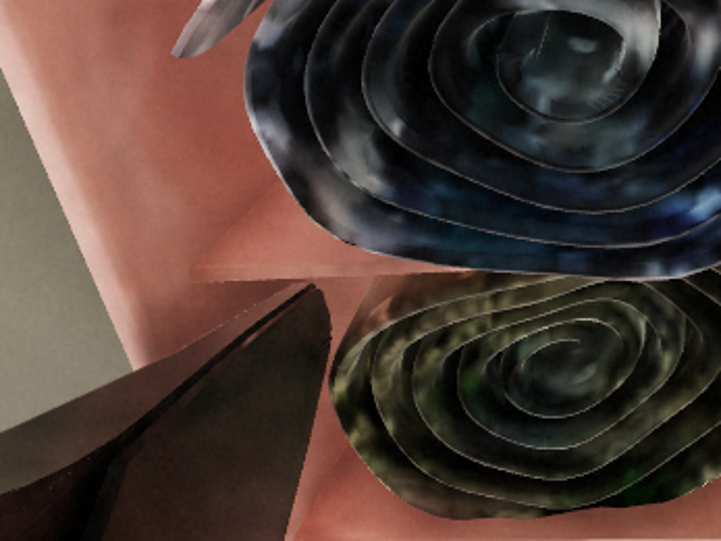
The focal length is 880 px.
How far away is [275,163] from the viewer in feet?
0.365

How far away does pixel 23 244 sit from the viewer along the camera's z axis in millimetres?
255

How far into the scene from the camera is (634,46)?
0.097 metres

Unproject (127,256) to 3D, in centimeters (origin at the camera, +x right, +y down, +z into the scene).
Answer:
(-3.0, -0.3, 12.9)

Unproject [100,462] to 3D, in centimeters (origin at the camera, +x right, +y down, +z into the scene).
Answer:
(-2.4, 1.8, 9.7)

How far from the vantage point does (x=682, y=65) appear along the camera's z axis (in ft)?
0.323

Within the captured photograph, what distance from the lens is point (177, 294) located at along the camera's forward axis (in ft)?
0.454

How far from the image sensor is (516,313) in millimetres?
139

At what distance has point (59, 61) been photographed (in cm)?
11.6

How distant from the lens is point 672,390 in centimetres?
14.9

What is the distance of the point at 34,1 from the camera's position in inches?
4.40

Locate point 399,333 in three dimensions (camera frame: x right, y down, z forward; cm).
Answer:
(0.8, 1.0, 14.6)
